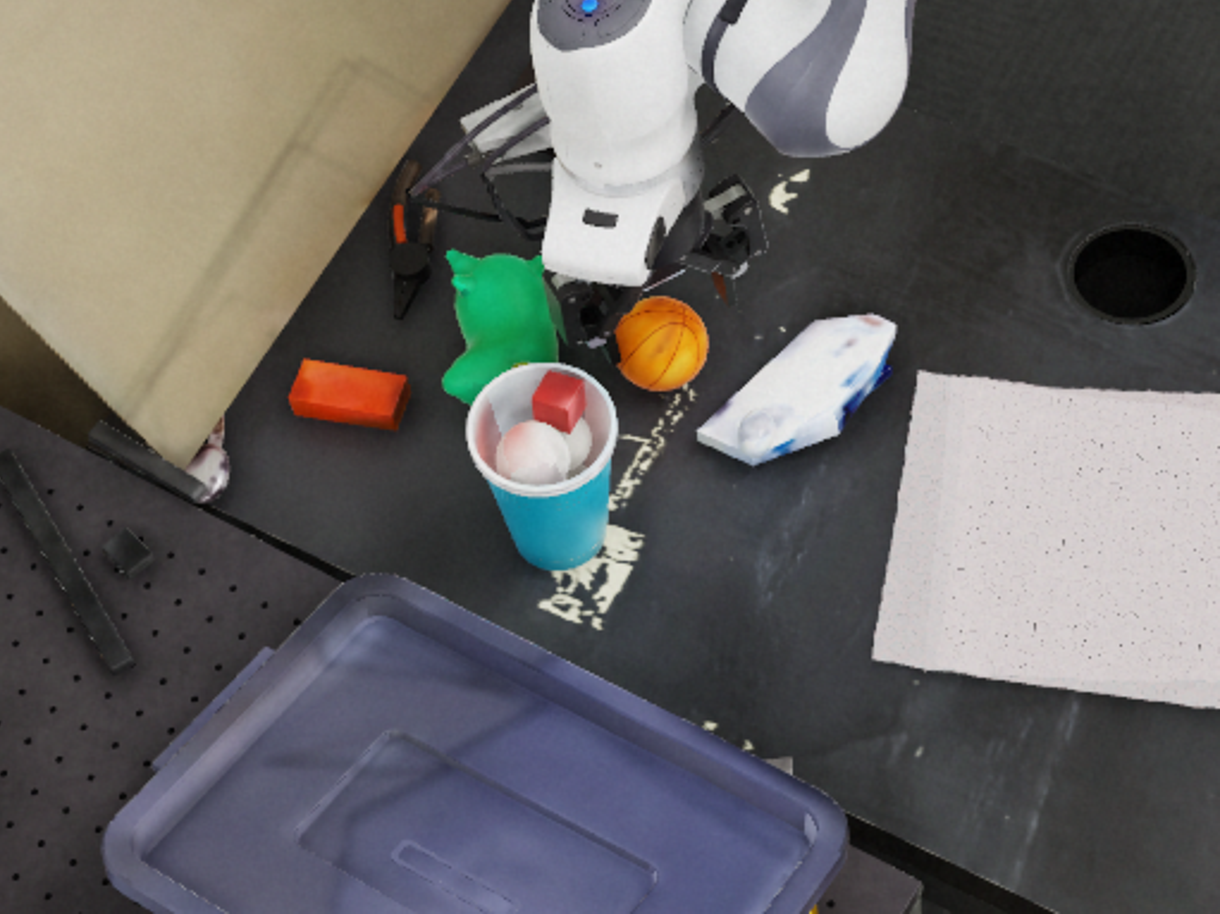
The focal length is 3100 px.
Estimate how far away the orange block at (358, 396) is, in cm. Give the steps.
Physical size ≈ 7.7 cm
Endpoints: (293, 386), (405, 404)
Size in pixels = √((405 - 293)² + (404 - 386)²) = 113 px
Distance from the camera = focal length × physical size / size in pixels = 3100 × 7.7 / 113 = 211.2 cm
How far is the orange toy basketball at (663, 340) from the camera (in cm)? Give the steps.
Physical size ≈ 6.2 cm
Endpoints: (627, 377), (694, 310)
Size in pixels = √((694 - 627)² + (377 - 310)²) = 95 px
Distance from the camera = focal length × physical size / size in pixels = 3100 × 6.2 / 95 = 202.3 cm
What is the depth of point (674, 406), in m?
2.060
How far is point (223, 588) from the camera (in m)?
1.950
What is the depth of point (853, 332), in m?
2.037
